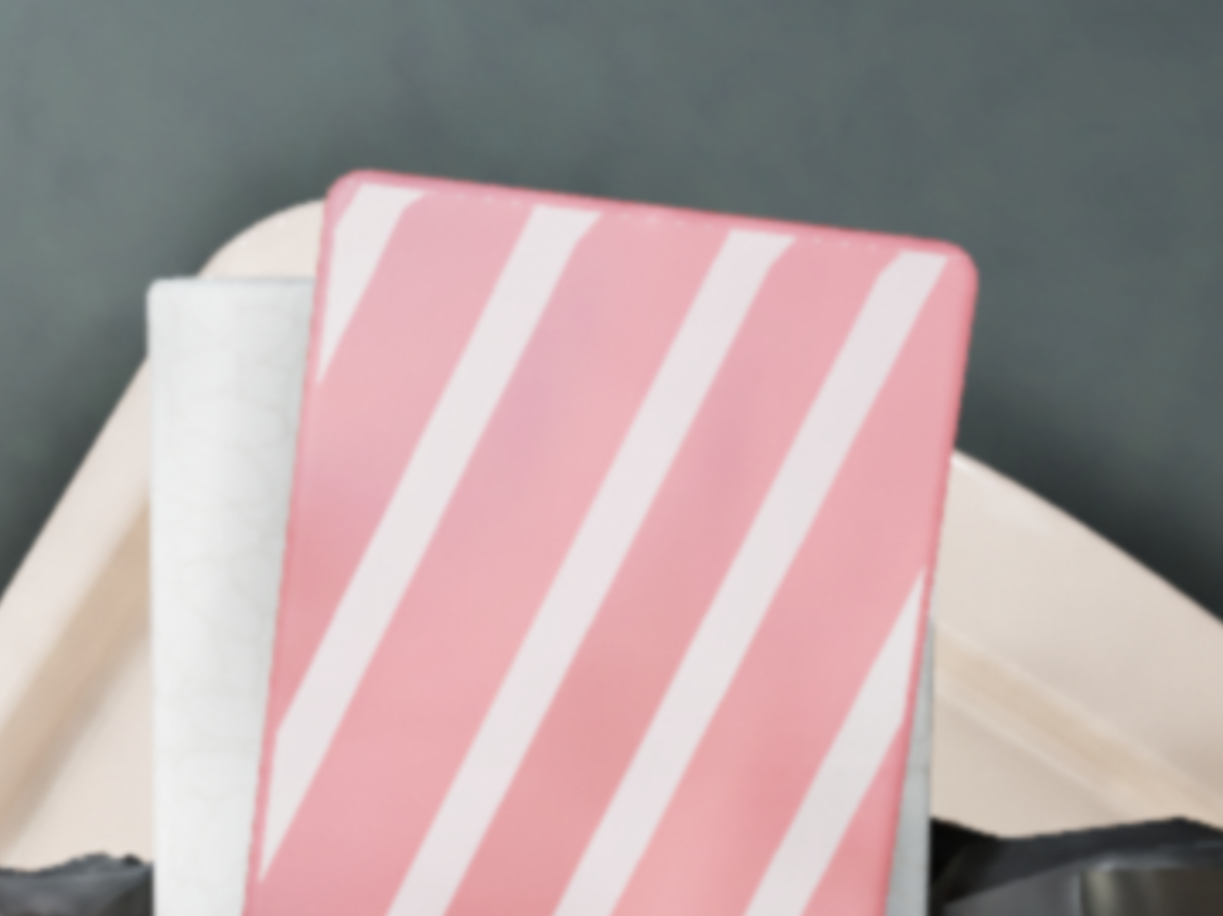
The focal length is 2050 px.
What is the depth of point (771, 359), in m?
0.08
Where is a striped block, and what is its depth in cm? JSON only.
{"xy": [683, 512], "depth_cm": 8.1}
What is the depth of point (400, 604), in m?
0.08
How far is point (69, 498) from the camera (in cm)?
18.7
